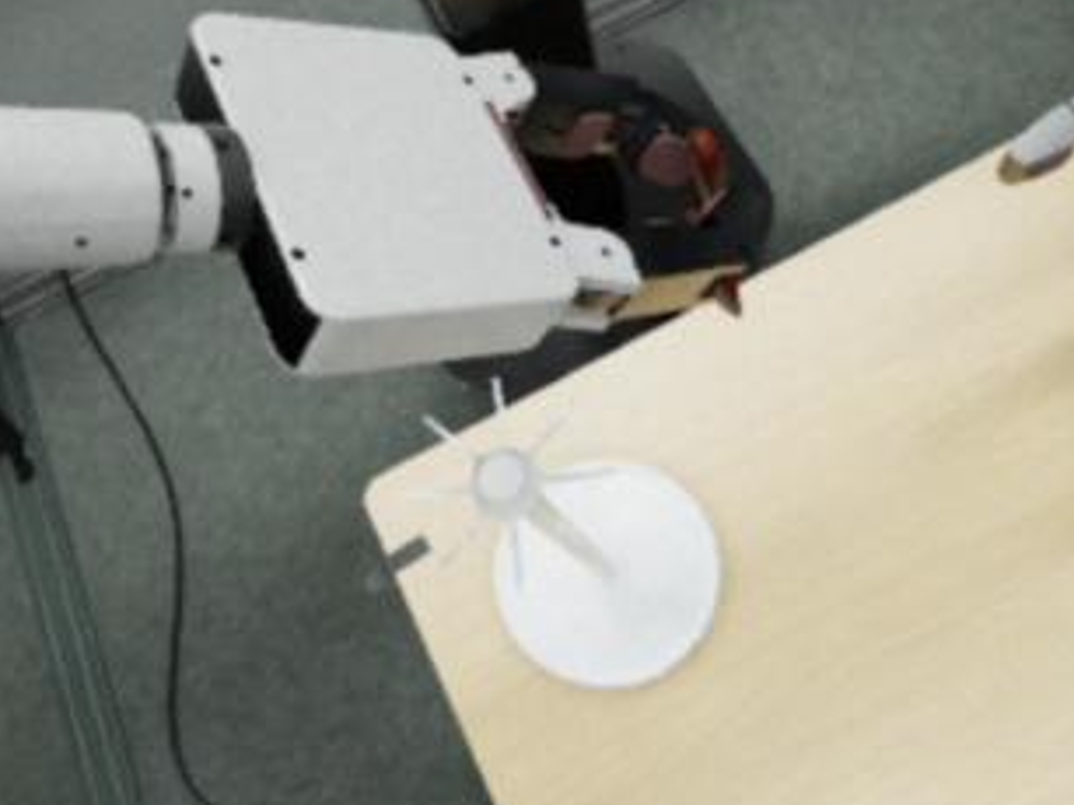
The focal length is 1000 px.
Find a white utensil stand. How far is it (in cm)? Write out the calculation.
Pixel: (585, 596)
Edge pixels: (497, 596), (629, 459)
Apparent size = √((629 − 497)² + (596 − 459)²) = 190 px
Physical size ≈ 17.8 cm
Distance from the camera = focal length × physical size / apparent size = 1000 × 17.8 / 190 = 93.7 cm
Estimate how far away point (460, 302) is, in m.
0.383
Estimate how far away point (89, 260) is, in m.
0.347
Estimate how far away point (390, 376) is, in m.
1.698
